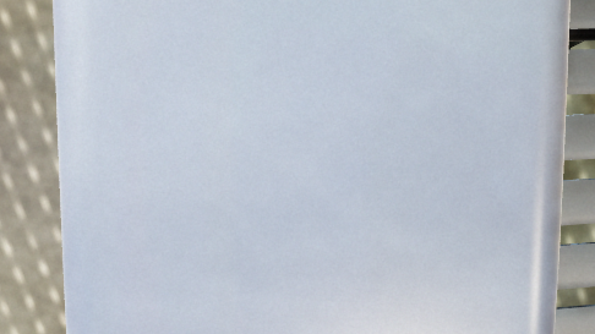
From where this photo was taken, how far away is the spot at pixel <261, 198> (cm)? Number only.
9.1

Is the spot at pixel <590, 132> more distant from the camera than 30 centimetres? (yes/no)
yes

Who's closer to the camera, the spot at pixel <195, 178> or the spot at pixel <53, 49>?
spot at pixel <195, 178>

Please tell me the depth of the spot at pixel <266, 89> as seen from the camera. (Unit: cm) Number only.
9.0

